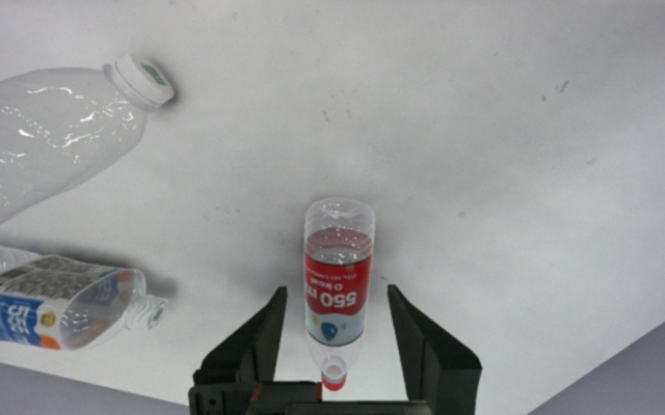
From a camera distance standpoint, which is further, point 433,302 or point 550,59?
point 433,302

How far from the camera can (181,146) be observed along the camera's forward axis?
17.6cm

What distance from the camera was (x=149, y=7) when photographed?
141mm

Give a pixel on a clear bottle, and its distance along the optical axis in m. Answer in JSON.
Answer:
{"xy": [333, 329], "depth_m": 0.173}

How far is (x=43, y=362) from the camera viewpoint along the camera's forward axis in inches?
10.72

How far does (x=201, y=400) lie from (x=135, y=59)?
20.4 cm

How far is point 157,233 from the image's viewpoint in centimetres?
20.6

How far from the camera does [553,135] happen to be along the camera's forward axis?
0.590 feet

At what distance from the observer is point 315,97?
6.46 inches

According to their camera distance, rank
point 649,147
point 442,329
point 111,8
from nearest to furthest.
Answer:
point 442,329 → point 111,8 → point 649,147

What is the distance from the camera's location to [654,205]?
8.20 inches

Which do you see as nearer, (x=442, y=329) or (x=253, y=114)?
(x=442, y=329)

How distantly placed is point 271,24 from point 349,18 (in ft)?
0.191

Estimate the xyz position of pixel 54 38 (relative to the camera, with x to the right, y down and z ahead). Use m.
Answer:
(-0.207, -0.126, 0.146)

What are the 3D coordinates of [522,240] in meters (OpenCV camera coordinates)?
(0.212, 0.037, 0.220)

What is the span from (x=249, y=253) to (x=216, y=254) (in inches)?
1.44

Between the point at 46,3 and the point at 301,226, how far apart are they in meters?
0.247

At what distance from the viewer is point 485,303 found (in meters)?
0.253
